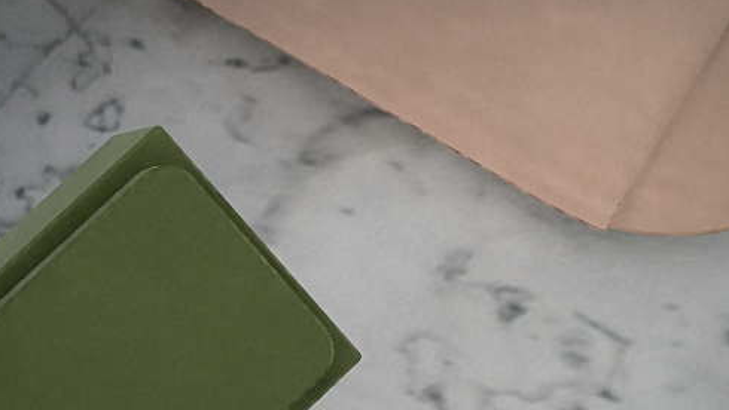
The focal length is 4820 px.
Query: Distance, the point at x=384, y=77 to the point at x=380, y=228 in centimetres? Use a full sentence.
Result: distance from the point at x=384, y=77 to the point at x=380, y=228 is roughly 2.0 cm
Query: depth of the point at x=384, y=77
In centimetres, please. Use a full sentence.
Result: The distance between the lens and the point at x=384, y=77 is 65.4 cm.
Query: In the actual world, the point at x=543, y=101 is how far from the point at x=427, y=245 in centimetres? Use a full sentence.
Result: The point at x=543, y=101 and the point at x=427, y=245 are 2.5 cm apart.
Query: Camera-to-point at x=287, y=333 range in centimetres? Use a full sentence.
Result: The z-distance from the camera to the point at x=287, y=333 is 48.2 cm.
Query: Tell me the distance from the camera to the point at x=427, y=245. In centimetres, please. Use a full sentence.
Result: The range from the camera to the point at x=427, y=245 is 65.5 cm.
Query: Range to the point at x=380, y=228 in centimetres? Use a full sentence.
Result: In camera coordinates, the point at x=380, y=228 has a depth of 65.6 cm.
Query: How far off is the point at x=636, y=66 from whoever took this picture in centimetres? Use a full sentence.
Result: The range from the camera to the point at x=636, y=66 is 65.7 cm.
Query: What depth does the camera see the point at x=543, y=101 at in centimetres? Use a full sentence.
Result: From the lens, the point at x=543, y=101 is about 65.5 cm away.
